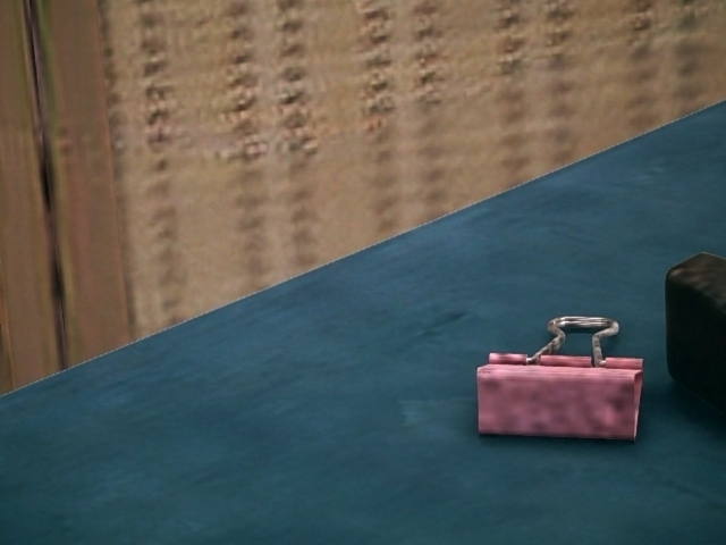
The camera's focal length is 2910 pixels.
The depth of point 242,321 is 64.8 cm.
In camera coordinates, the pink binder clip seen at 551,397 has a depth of 58.5 cm.
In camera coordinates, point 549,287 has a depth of 65.8 cm.
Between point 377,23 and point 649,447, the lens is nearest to point 649,447.
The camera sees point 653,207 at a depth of 69.9 cm.
